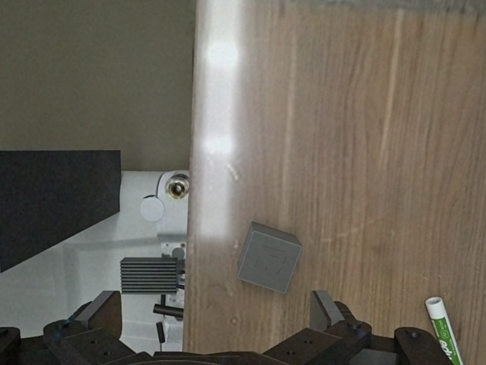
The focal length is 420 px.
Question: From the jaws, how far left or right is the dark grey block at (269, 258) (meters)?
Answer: That's 0.040m right.

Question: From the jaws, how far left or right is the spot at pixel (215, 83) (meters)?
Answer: That's 0.016m left.

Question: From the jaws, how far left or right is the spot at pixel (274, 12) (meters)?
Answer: That's 0.046m right.

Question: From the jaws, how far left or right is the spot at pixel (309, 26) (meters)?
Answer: That's 0.084m right.

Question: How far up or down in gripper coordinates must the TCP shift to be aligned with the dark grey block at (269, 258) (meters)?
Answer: It's 0.035m down.

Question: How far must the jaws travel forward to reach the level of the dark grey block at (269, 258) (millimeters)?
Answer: About 226mm.

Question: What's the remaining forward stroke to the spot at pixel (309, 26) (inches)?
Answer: About 11.1in along the axis.

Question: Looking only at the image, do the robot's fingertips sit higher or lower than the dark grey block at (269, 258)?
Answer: The robot's fingertips are lower in the image.

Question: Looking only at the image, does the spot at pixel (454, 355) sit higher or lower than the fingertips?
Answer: The spot at pixel (454, 355) is lower in the image.

